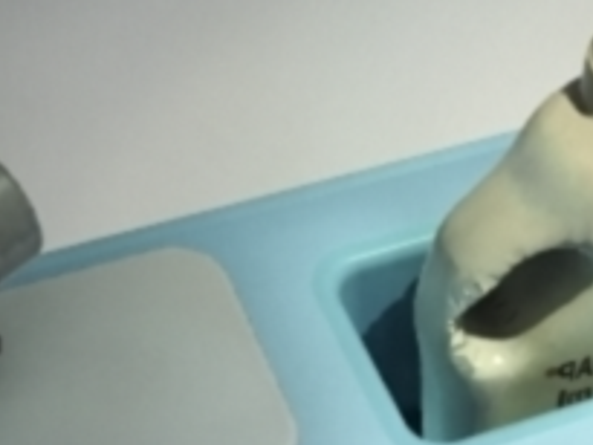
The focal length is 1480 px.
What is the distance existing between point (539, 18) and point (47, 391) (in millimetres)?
284

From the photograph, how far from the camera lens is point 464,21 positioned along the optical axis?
0.459m

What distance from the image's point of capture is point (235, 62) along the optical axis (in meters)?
0.447

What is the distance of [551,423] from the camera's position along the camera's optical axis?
226mm

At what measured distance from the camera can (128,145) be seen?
0.421 m

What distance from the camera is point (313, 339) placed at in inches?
9.42

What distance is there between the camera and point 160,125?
1.402ft

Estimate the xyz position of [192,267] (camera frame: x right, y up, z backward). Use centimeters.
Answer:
(-1.6, -0.7, -23.1)

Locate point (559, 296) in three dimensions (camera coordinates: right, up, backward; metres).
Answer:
(0.042, -0.012, -0.235)

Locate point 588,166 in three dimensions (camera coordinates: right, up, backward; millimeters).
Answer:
(43, 8, -215)

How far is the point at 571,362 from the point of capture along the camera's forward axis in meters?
0.240

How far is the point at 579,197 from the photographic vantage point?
21.7 centimetres

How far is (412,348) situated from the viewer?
27.1cm
